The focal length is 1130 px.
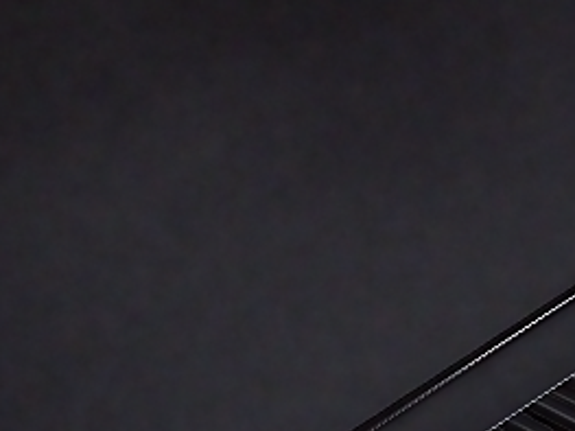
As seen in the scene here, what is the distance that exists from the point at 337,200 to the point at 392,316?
0.02m

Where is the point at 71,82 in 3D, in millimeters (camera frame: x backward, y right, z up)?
(-101, -19, 12)

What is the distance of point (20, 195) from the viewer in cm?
10.4

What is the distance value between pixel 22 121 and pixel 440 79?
4.6 cm

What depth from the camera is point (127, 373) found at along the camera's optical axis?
122mm

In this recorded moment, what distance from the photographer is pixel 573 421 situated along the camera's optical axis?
201 mm

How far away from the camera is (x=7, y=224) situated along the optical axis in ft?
0.34

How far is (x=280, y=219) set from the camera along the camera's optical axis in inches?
4.80

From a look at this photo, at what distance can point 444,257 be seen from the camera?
0.14m

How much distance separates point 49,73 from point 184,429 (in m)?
0.05

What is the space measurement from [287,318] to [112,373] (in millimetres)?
22

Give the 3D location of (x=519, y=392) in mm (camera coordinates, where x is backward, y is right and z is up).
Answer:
(-159, 33, -25)

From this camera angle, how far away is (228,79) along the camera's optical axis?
10.9cm

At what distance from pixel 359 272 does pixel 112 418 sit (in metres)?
0.03

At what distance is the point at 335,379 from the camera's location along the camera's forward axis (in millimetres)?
140

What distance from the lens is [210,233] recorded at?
118 millimetres

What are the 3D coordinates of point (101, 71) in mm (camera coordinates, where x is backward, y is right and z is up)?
(-102, -17, 13)
